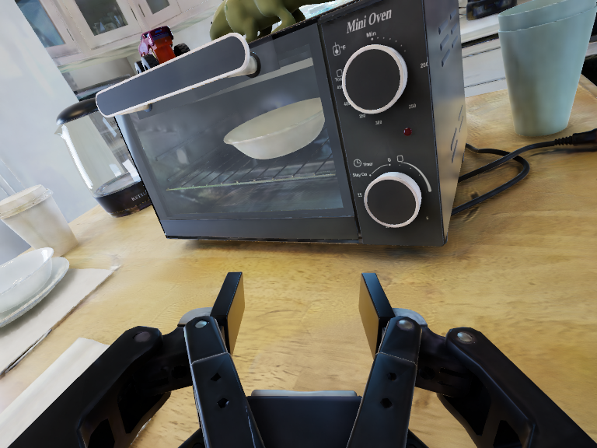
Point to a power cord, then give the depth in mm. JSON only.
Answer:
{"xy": [576, 139], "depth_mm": 349}

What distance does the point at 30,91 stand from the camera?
1385 mm

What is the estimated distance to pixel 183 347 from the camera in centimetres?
11.2

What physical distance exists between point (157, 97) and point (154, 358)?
25.3 cm

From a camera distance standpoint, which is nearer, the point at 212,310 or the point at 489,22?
the point at 212,310

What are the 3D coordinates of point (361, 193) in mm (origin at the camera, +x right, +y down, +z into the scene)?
(53, -26, 276)

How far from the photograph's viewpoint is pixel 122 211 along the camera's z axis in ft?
2.178

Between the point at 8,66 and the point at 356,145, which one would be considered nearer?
the point at 356,145

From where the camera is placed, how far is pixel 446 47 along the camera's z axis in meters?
0.274

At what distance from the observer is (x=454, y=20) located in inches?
12.51

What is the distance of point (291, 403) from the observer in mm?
89

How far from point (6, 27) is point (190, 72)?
1.674 metres

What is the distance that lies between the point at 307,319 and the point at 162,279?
22.1 cm

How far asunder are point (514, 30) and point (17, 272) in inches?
29.98

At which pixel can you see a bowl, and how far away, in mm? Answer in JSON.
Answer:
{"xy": [25, 283], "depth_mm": 444}

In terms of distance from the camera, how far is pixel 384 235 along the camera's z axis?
28.3cm

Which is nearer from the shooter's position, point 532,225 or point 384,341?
point 384,341

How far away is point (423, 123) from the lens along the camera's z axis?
22.7 centimetres

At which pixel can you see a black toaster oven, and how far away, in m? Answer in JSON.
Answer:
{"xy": [364, 95], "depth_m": 0.222}

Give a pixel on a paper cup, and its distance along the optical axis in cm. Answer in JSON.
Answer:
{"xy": [50, 223], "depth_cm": 57.0}

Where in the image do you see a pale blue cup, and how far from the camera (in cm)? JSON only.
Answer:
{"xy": [543, 80], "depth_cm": 36.8}

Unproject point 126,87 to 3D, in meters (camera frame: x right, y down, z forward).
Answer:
(-0.161, -0.127, 0.305)
